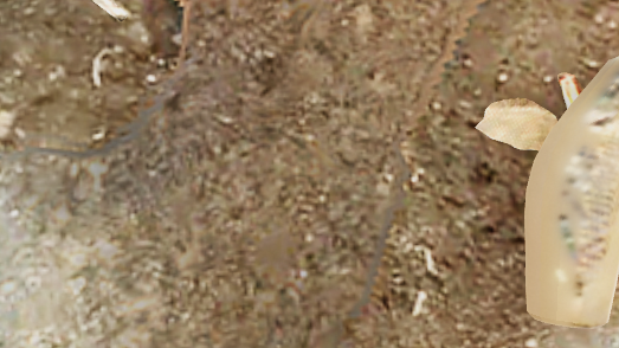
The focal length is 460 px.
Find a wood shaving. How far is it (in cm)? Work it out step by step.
Position in the image: (521, 129)
Opposite edges: (505, 143), (530, 100)
Size in pixels = √((530 - 505)² + (143 - 100)²) = 50 px
Real size ≈ 2.7 cm
Depth = focal length × real size / size in pixels = 460 × 2.7 / 50 = 24.8 cm
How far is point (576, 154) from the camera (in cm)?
21.4
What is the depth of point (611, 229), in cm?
21.1
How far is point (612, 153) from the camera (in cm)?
20.9
